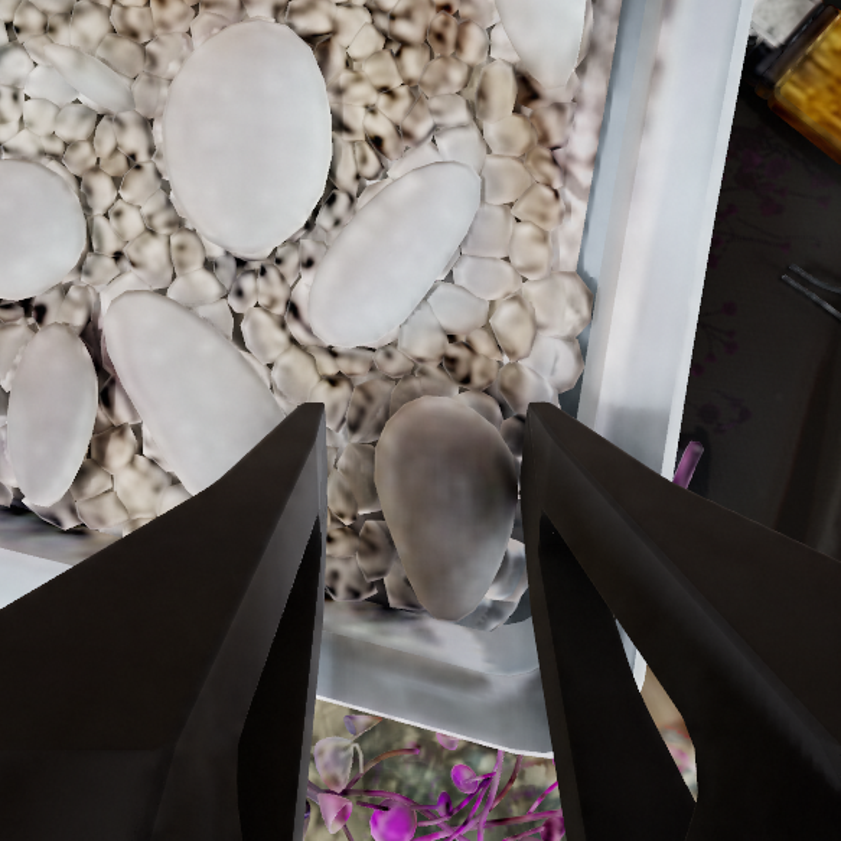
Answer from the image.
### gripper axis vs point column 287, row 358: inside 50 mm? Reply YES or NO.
YES

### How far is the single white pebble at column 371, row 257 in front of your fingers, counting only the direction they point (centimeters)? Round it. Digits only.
2

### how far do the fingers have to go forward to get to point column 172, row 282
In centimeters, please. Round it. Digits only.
3

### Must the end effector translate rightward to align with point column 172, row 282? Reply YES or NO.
NO

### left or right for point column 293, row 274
left

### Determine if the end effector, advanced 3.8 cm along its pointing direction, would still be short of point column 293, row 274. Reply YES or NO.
NO

